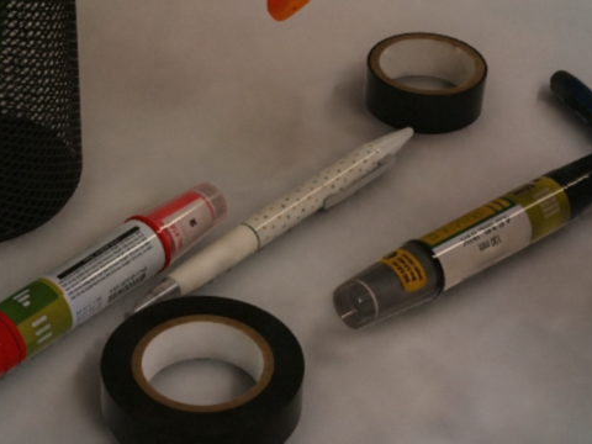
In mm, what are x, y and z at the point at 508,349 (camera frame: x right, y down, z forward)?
(69, 41, 502)

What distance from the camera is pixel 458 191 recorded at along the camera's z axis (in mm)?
569

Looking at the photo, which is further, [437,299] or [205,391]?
[437,299]

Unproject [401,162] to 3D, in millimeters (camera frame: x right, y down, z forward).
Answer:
(40, -22, 582)

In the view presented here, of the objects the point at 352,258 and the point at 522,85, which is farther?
the point at 522,85

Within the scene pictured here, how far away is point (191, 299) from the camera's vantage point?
49.0 centimetres

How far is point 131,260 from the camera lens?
0.50m

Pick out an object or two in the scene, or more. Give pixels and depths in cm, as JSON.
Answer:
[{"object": "red marker", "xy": [64, 299], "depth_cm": 48.6}, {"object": "black marker", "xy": [532, 204], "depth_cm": 53.3}, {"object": "white pen", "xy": [267, 222], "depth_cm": 53.3}, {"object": "black tape", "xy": [184, 339], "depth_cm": 48.5}]

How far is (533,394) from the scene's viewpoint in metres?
0.49

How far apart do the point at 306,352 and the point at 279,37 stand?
0.636 feet

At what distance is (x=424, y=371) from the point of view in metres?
0.49

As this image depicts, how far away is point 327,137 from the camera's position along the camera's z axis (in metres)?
0.59

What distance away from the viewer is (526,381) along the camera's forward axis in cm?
49.1

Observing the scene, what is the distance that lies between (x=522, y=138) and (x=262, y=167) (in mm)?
103

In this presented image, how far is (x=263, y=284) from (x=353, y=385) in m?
0.06

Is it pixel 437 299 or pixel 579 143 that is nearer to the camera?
pixel 437 299

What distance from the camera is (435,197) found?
0.57m

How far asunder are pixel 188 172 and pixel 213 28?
10.3 cm
